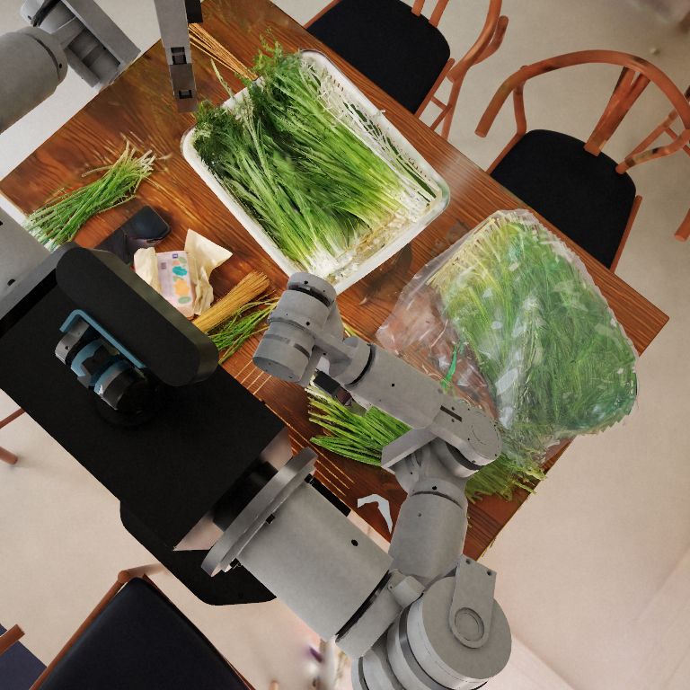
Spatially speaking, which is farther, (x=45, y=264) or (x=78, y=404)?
(x=45, y=264)

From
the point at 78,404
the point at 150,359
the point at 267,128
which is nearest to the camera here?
the point at 150,359

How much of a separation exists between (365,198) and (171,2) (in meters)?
0.553

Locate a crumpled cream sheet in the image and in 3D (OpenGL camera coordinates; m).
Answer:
[207, 251], at (-0.269, 0.183, -1.482)

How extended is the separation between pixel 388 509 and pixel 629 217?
1.033 m

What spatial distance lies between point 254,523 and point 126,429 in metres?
0.161

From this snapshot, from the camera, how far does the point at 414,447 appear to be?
110.2 cm

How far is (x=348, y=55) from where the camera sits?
198.8 centimetres

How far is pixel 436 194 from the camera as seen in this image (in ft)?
4.813

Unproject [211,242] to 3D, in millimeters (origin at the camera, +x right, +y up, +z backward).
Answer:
(-259, 200, -1478)

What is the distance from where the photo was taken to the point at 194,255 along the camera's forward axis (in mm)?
1483

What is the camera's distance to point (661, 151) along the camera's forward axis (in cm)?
181.1

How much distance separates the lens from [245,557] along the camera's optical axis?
2.647ft

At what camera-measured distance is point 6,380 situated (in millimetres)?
778

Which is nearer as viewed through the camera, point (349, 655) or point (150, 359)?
point (150, 359)

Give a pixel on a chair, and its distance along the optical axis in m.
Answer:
[596, 188], 1.922 m

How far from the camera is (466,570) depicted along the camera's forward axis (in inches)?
31.43

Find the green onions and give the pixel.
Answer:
(331,225)

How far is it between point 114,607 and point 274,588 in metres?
0.975

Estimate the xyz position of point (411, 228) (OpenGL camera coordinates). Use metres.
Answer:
(0.124, 0.218, -1.427)
